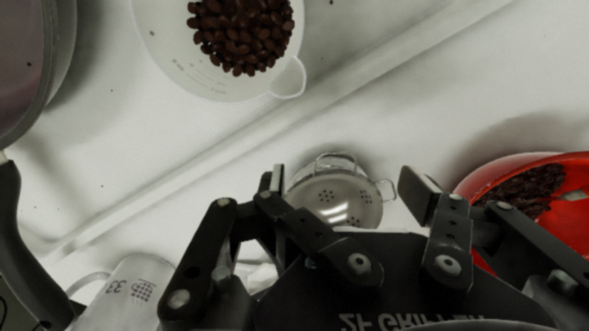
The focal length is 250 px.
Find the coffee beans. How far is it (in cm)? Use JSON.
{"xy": [236, 28], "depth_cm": 16.9}
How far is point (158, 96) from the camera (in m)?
0.22
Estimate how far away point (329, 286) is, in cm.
7.4
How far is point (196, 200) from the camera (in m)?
0.28
